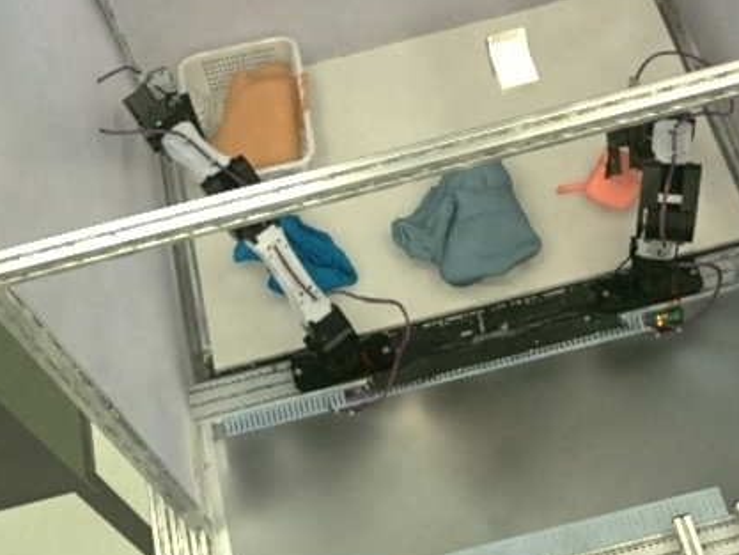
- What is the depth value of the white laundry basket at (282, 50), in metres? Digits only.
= 2.5
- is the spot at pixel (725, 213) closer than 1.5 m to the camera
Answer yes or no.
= No.
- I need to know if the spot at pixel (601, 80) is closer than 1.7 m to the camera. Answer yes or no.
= No.
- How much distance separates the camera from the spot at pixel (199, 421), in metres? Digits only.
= 2.1
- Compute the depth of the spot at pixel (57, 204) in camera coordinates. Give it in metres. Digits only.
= 1.6
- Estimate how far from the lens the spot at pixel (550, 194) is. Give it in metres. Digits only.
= 2.3
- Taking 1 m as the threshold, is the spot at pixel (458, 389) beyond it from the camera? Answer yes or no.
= Yes.
